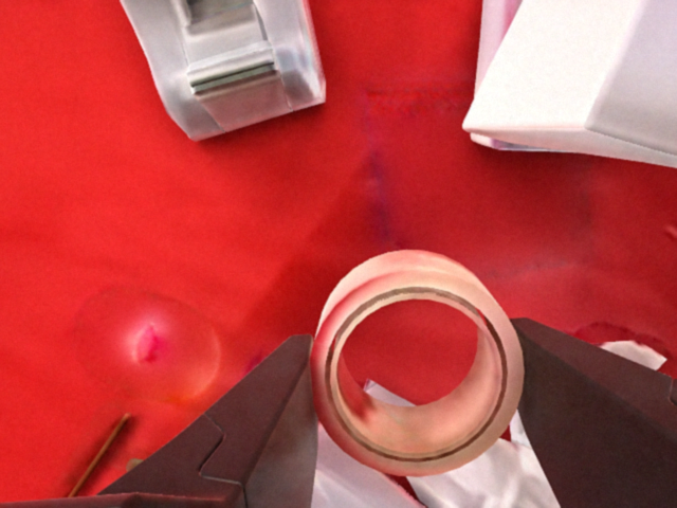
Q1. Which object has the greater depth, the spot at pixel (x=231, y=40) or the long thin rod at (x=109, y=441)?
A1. It would be the long thin rod at (x=109, y=441).

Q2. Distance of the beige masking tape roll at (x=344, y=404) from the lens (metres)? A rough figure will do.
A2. 0.10 metres.

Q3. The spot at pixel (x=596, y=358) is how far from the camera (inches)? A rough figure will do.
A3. That's 3 inches.

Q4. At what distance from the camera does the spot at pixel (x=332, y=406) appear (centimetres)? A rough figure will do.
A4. The camera is 10 centimetres from the spot at pixel (x=332, y=406).

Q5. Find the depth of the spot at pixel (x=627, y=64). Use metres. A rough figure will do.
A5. Looks like 0.11 metres.

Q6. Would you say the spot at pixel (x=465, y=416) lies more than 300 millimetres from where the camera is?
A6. No.

